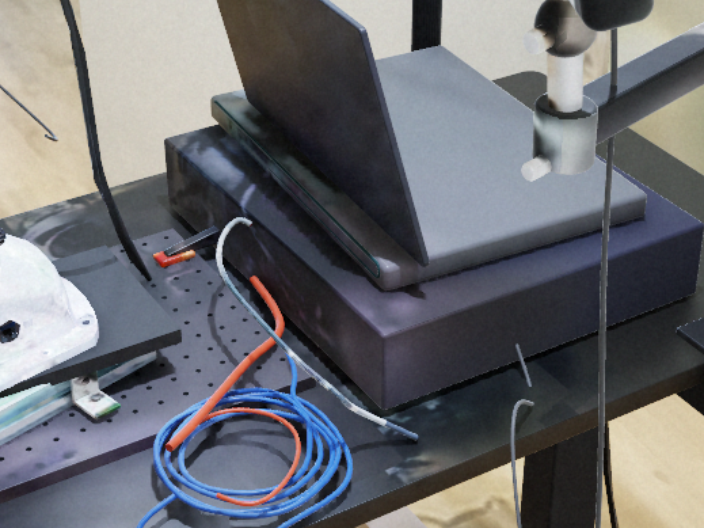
Measure how far the point at 214,152 and the laptop computer near 438,162 are from each other. Give it in cm. Digits only.
Answer:
25
Work out how far the point at 7,299 is from the camera's viewpoint. Give it in cm. Digits only.
Answer:
135
65 centimeters: is the laptop computer near 438,162 farther than that from the camera? (Y/N)
Answer:
Y
